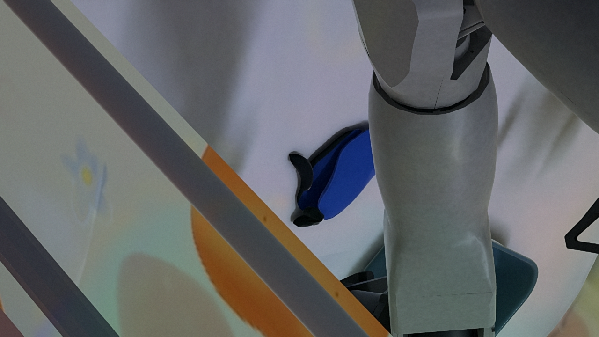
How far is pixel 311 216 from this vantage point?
2.280 meters

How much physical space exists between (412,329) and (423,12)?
388 millimetres

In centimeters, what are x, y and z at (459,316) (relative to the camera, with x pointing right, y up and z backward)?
(13.9, -12.9, -188.9)

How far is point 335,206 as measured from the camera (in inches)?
89.95

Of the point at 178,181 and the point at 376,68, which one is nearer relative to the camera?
the point at 178,181

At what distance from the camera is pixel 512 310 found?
2.589 meters

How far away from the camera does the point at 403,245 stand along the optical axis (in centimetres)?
182.8

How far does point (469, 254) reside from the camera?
183.1 cm

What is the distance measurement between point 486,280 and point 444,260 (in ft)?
0.146

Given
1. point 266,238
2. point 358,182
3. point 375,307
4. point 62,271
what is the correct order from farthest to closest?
point 358,182, point 375,307, point 266,238, point 62,271

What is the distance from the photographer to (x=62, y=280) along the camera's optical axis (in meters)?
1.265

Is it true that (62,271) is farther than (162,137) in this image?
No

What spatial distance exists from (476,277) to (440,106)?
0.199m

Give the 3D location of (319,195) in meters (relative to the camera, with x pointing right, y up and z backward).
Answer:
(0.021, -0.029, -2.291)

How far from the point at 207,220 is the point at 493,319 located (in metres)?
0.560

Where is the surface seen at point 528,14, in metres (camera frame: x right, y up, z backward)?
(0.166, 0.111, -1.575)

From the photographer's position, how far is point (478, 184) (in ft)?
5.830

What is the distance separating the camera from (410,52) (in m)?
1.646

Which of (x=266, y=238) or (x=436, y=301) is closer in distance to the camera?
(x=266, y=238)

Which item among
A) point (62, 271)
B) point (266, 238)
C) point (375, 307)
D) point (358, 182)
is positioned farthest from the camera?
point (358, 182)

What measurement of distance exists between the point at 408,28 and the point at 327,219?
69.4 centimetres

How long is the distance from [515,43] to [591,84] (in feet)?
0.215

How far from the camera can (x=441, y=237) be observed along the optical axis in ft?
5.945
